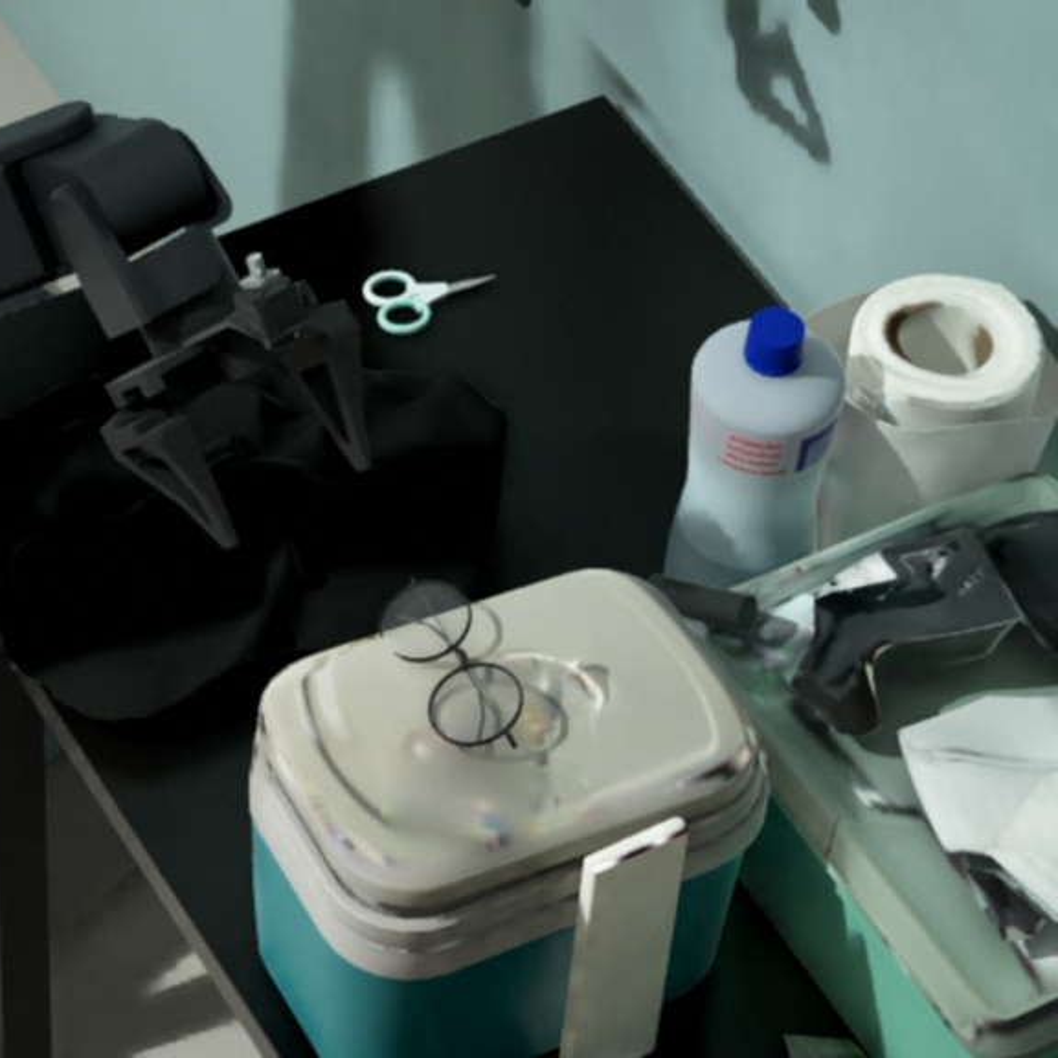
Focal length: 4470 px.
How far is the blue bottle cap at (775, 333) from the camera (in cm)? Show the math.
Actual size ≈ 3.6 cm
Edges: (771, 370), (778, 307)
Apparent size = sqrt((778 - 771)^2 + (370 - 307)^2) = 63 px
Depth = focal length * actual size / apparent size = 4470 * 3.6 / 63 = 255.4 cm
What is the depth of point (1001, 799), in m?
2.330
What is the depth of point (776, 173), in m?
2.733
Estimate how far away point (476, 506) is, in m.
2.634
